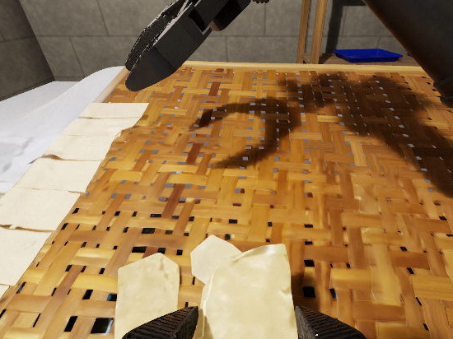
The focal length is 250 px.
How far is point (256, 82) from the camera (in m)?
0.570
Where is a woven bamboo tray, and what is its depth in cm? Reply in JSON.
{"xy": [389, 293], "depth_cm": 27.0}
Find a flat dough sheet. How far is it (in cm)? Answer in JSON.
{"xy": [234, 318], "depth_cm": 17.0}
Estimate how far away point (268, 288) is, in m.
0.183
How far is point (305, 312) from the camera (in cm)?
15.7
